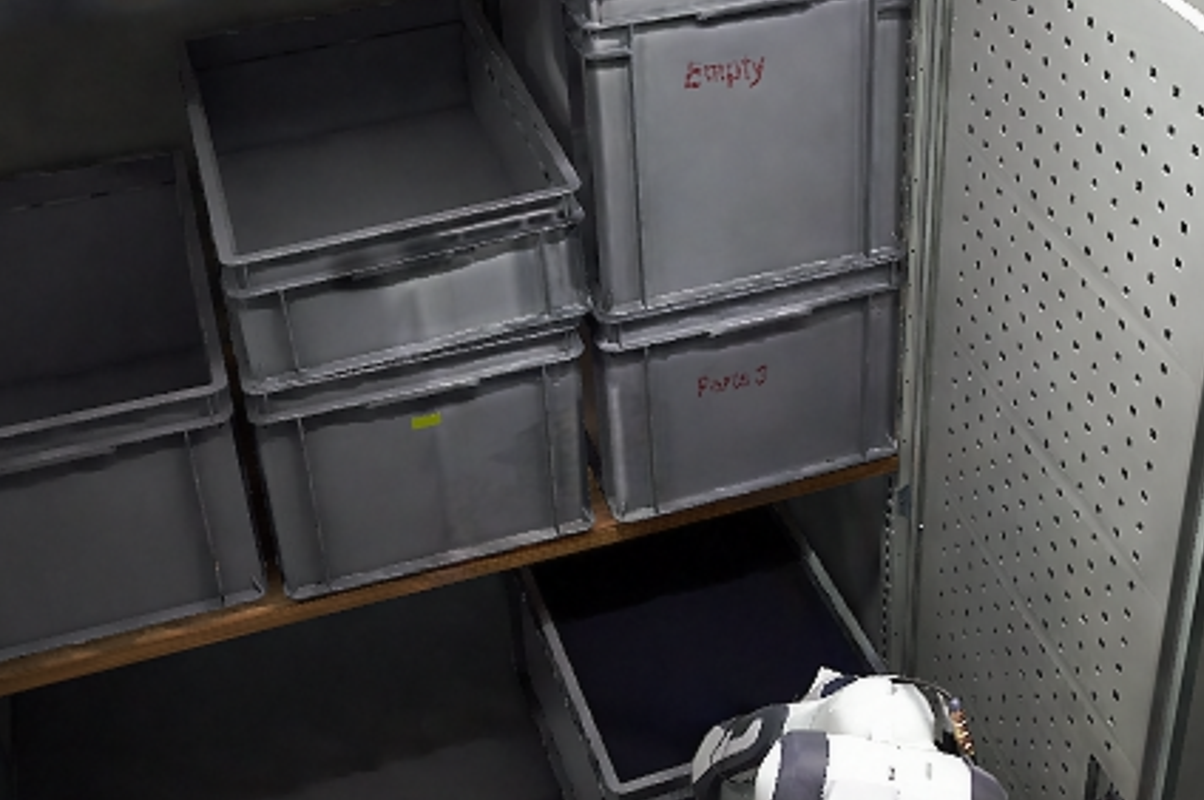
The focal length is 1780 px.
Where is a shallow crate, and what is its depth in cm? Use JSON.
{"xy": [424, 200], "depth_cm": 231.4}
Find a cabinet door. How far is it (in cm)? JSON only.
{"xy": [1071, 699], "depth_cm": 196.5}
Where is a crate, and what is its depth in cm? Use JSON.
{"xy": [32, 523], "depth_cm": 198.7}
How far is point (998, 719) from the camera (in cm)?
219.3
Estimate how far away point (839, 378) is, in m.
2.27
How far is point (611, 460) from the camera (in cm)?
225.1
